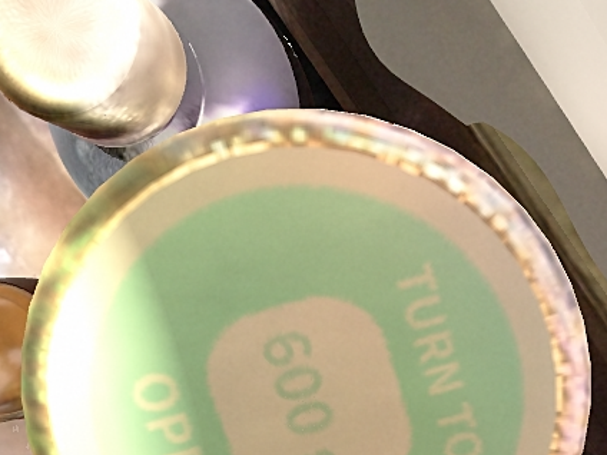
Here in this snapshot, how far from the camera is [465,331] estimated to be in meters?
0.062

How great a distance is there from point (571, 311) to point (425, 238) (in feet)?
0.079

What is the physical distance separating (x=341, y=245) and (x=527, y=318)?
1.14 inches

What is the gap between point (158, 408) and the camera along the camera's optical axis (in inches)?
2.61

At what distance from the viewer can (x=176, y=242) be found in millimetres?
68

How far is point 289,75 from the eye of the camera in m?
0.164

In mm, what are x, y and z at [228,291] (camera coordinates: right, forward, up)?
(-10, 67, -10)

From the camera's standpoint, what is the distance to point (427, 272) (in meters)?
0.064

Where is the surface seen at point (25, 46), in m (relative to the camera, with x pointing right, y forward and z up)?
(-0.054, 0.114, 0.034)

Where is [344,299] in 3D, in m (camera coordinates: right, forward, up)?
(0.007, 0.065, -0.011)

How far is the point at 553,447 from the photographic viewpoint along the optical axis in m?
0.059

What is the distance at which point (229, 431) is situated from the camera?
6.5cm

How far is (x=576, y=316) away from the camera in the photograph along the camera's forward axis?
6.1cm

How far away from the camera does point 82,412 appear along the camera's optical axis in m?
0.067
